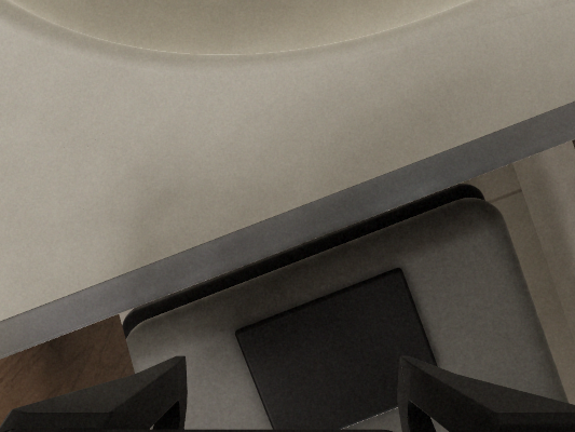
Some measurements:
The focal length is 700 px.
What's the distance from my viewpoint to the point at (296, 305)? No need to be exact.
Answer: 78 cm.
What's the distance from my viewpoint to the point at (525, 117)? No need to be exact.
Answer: 20 cm.
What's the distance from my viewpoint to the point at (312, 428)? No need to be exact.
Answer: 79 cm.
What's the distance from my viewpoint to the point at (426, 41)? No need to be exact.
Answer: 19 cm.
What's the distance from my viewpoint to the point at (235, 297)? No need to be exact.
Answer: 79 cm.
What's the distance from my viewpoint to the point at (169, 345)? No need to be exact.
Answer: 78 cm.
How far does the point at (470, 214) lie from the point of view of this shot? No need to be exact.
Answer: 79 cm.
